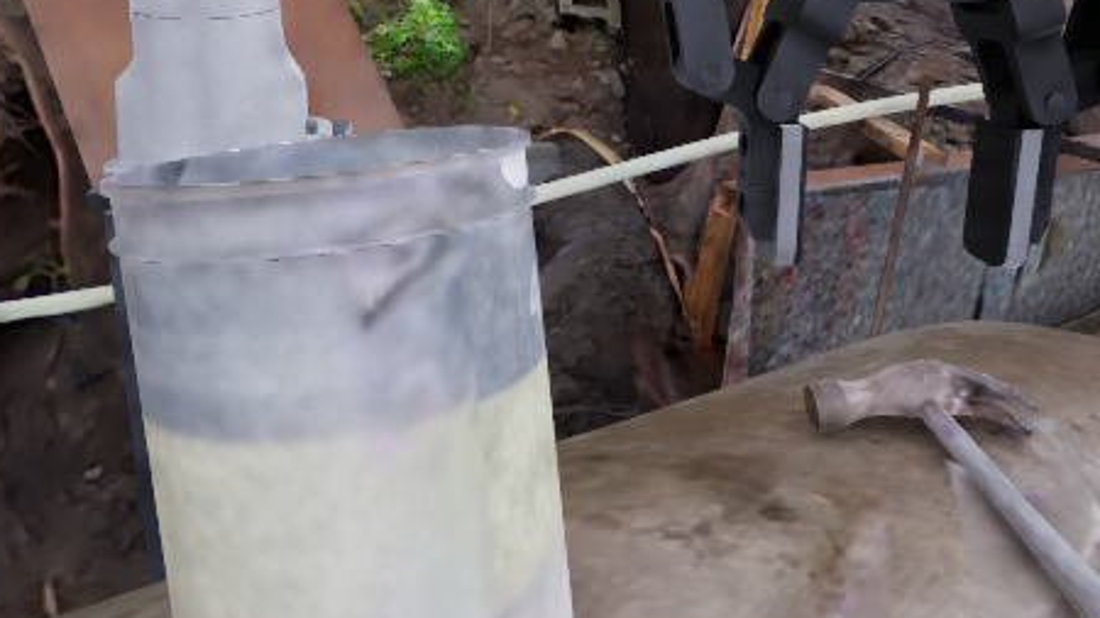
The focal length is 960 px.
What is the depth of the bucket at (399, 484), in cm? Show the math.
Physical size ≈ 15.2 cm
Edges: (152, 475), (552, 425)
Apparent size = √((552 − 152)² + (475 − 425)²) = 403 px
Depth = focal length × physical size / apparent size = 960 × 15.2 / 403 = 36.2 cm
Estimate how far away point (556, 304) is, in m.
1.332
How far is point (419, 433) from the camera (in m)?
0.335
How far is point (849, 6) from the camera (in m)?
0.232
